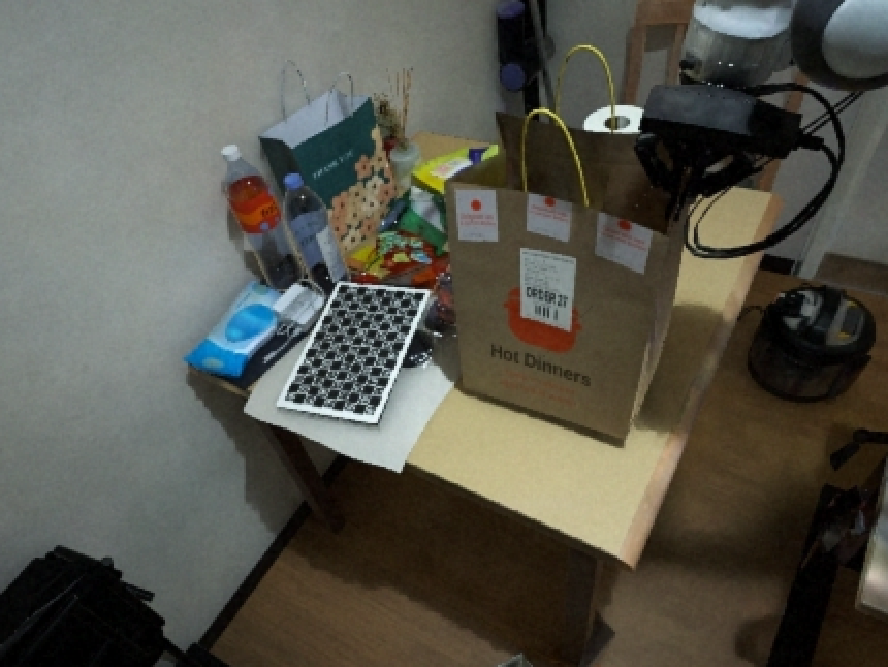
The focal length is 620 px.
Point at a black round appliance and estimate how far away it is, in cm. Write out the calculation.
Pixel: (812, 356)
Edge pixels: (799, 285), (821, 400)
Span in pixels = sqrt((821 - 799)^2 + (400 - 285)^2) = 117 px
True span: about 34.2 cm
Distance = focal length * true span / span in pixels = 620 * 34.2 / 117 = 181.2 cm
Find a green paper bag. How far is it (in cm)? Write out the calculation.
Pixel: (341, 137)
Edge pixels: (270, 169), (381, 138)
Span in pixels = sqrt((381 - 270)^2 + (169 - 138)^2) = 115 px
True span: about 23.8 cm
Distance = focal length * true span / span in pixels = 620 * 23.8 / 115 = 128.3 cm
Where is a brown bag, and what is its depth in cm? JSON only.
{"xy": [525, 281], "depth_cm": 84.0}
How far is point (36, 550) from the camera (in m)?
1.109
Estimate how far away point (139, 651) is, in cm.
111.3
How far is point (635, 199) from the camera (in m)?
0.867
